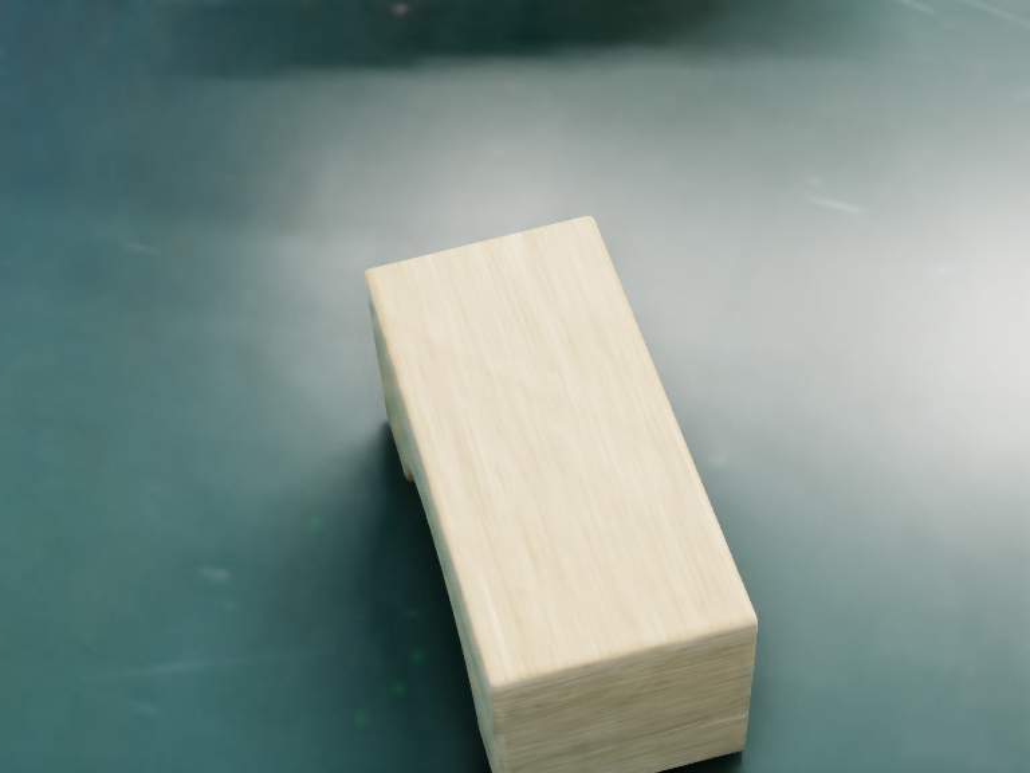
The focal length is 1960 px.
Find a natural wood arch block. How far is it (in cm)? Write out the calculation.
Position in the image: (554, 377)
Edge pixels: (434, 545), (695, 468)
Size in the image = sqrt((695 - 434)^2 + (545 - 468)^2) = 272 px
True size: about 2.9 cm
Depth = focal length * true size / size in the image = 1960 * 2.9 / 272 = 20.9 cm
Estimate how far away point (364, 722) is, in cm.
23.0
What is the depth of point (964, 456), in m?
0.242
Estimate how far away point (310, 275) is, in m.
0.272
